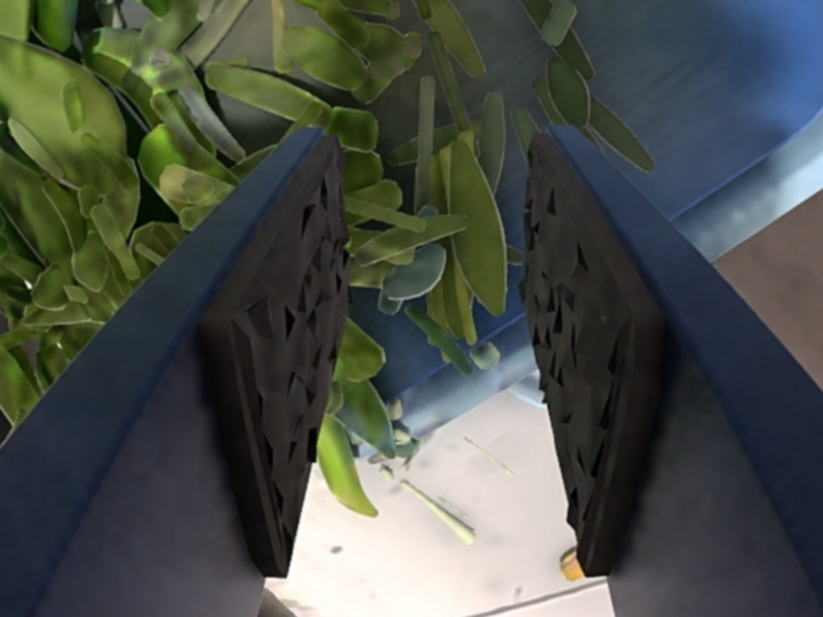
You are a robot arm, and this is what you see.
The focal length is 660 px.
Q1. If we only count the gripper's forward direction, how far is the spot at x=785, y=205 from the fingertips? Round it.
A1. 2 inches

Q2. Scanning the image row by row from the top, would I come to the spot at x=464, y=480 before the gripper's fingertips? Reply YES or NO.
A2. NO

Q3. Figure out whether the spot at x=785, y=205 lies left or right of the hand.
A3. right

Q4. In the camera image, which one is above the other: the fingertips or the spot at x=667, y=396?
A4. the fingertips

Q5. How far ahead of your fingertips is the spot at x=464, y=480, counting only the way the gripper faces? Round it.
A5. 3 inches

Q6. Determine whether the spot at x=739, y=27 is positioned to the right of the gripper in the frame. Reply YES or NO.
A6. YES

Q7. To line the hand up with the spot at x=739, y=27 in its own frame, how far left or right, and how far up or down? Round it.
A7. 2 inches right and 1 inch up

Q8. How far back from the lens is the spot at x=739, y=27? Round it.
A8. 5 inches

